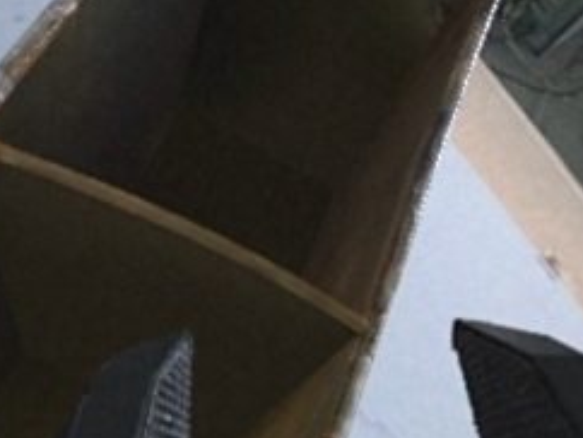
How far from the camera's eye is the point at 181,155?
33.4 cm

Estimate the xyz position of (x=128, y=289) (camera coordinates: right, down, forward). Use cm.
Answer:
(-4.5, 2.0, 17.8)

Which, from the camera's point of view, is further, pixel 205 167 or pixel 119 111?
pixel 205 167

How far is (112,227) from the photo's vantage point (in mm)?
152

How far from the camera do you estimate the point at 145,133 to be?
289 mm

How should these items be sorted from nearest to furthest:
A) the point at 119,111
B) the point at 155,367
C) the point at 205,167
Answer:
the point at 155,367 → the point at 119,111 → the point at 205,167

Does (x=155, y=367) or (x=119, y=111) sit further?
(x=119, y=111)

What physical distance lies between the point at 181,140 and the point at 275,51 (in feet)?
0.243

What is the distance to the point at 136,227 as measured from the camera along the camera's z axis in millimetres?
149

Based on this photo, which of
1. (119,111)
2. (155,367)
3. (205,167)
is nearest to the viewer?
(155,367)

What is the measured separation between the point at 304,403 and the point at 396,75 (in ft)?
0.537

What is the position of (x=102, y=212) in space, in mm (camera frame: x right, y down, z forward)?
(-43, -1, 148)

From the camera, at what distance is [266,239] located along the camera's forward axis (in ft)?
1.077

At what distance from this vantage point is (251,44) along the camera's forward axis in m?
0.296

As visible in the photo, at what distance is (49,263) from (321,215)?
7.40 inches

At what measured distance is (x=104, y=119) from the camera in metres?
0.224

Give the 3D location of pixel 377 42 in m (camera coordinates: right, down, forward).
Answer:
(0.035, -0.072, 0.272)

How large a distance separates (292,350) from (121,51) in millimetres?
110

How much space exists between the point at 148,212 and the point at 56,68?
53mm

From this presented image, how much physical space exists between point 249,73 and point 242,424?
163 mm

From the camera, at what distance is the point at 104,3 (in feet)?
0.589

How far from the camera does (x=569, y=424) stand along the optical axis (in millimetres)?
65
